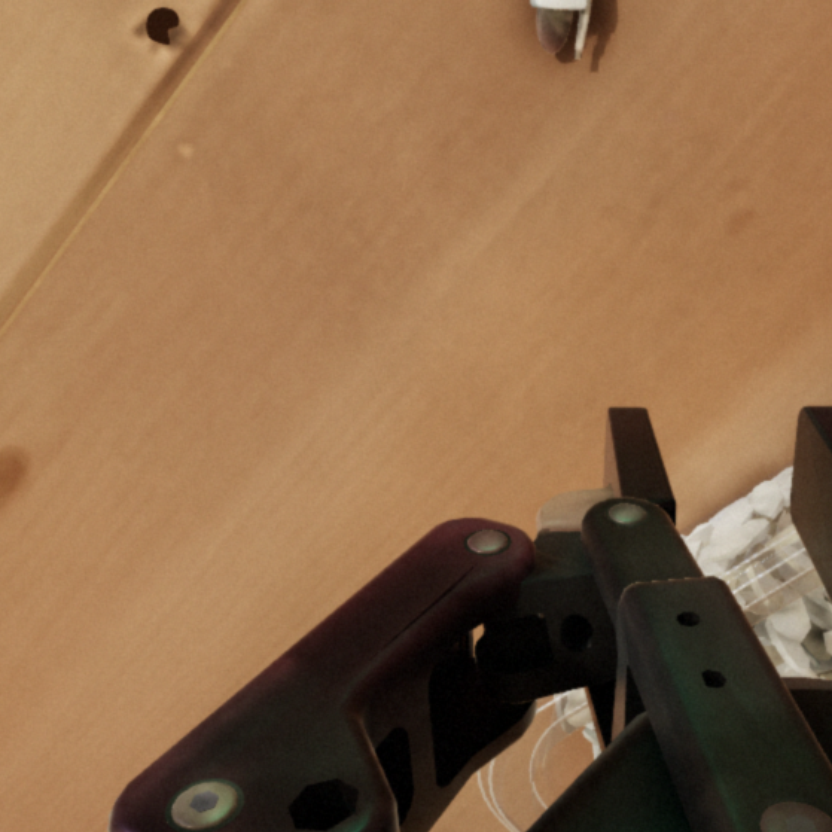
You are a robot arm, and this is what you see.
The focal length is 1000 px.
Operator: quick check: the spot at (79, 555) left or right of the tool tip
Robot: Confirmed: left.
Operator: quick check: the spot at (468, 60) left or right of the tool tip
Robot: Confirmed: left.
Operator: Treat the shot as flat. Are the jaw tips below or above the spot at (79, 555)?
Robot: The jaw tips appear above the spot at (79, 555) in the shot.
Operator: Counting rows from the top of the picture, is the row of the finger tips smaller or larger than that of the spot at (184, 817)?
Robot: The row number is smaller for the finger tips.
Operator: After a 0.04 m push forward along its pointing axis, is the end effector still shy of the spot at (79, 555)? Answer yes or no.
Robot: Yes
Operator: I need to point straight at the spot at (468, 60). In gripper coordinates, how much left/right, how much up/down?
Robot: It's 0.046 m left and 0.059 m up in the gripper's frame.
